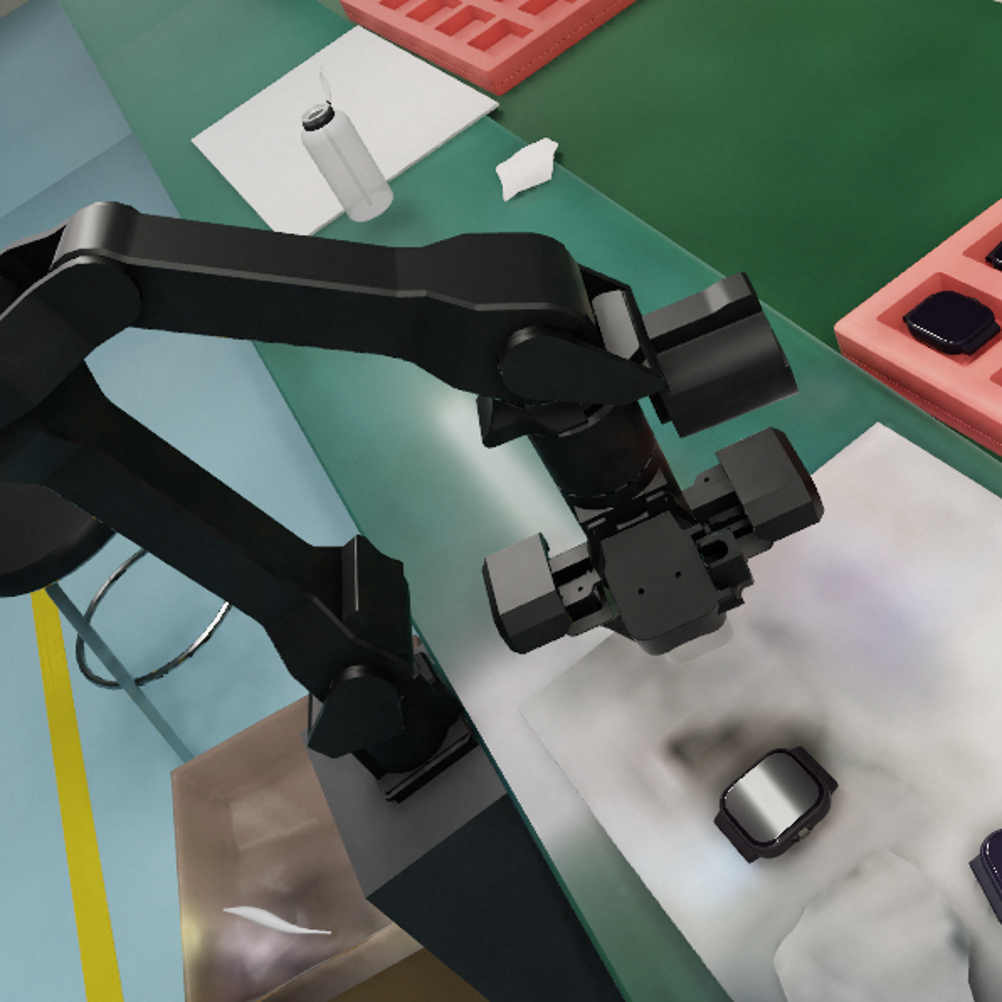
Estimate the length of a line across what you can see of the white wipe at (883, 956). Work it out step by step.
Physical size ≈ 8.8 cm
Edge pixels: (778, 974), (969, 943)
Size in the image = √((969 - 778)² + (974 - 943)²) = 193 px
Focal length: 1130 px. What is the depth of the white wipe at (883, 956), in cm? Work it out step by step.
Depth = focal length · physical size / size in the image = 1130 · 8.8 / 193 = 51.5 cm
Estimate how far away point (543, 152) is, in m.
1.175
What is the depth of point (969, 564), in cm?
64.6
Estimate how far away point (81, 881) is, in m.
1.738
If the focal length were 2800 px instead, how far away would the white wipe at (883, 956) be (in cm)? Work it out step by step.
Depth = focal length · physical size / size in the image = 2800 · 8.8 / 193 = 127.7 cm
